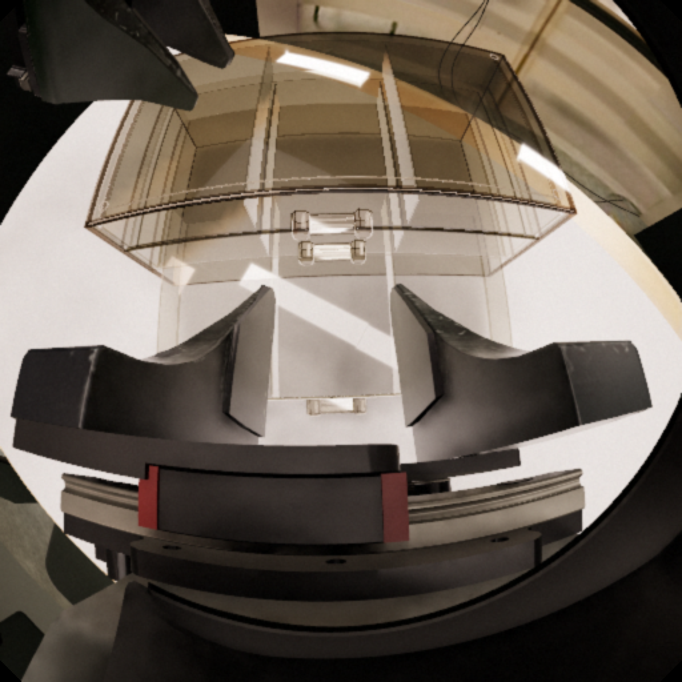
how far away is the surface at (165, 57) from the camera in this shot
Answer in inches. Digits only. 3.2
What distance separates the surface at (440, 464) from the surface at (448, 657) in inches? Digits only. 2.8
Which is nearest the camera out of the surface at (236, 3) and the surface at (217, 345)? surface at (217, 345)
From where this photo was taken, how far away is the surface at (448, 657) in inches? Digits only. 0.5
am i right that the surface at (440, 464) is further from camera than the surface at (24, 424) Yes.
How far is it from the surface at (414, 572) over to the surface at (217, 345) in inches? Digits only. 2.9
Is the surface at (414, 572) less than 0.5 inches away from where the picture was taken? No.
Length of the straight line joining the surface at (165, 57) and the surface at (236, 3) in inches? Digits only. 39.9
